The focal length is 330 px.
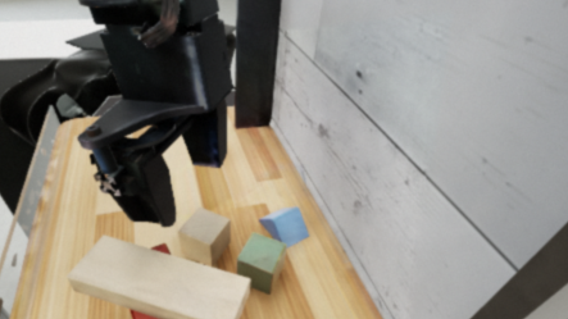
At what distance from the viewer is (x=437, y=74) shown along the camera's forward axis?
0.168 m

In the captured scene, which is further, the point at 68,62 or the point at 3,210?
the point at 3,210

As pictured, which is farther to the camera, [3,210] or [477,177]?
[3,210]

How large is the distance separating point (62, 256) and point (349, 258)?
0.232 metres

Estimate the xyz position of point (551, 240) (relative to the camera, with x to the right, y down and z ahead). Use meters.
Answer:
(0.065, 0.020, 0.079)

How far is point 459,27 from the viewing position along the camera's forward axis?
0.153 meters

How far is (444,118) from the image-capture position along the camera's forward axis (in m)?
0.166

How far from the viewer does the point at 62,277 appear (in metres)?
0.238

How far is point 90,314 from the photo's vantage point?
218 millimetres

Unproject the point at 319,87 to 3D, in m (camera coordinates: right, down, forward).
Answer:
(0.031, -0.062, 0.291)

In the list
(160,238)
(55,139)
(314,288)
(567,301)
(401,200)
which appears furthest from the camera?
(55,139)

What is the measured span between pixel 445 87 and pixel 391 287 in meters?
0.138

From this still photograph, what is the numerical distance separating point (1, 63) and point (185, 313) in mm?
695

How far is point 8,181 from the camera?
0.551m

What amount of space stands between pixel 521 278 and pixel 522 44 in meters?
0.090

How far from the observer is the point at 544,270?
8.1 cm

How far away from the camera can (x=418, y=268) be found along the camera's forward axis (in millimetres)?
195
